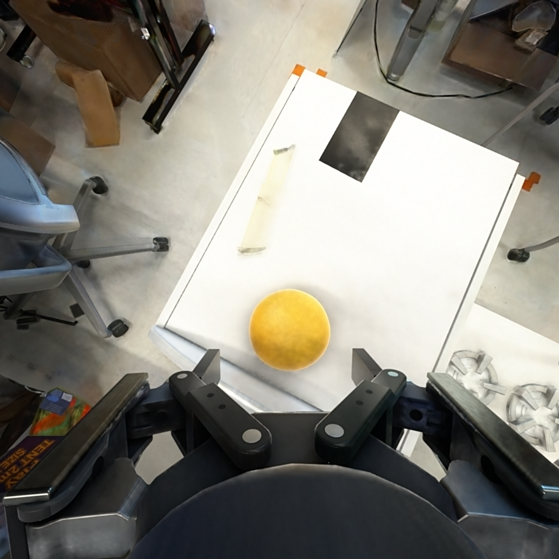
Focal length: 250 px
how far between the orange ball shaped fruit located at <289, 332> and the point at <498, 312>
about 1270 millimetres
Let me check the distance from the point at <411, 39> to the point at <139, 92>.
about 1285 millimetres
Check the photo: how much farther is the point at <327, 204> than the orange ball shaped fruit located at <289, 332>?
about 76 millimetres
camera to the point at <139, 92> distance pls
about 1141 millimetres
Please tell me the depth of the point at <411, 39> as seen from the camera.
about 1157 millimetres
depth from camera for the point at <77, 173>
about 1126 millimetres
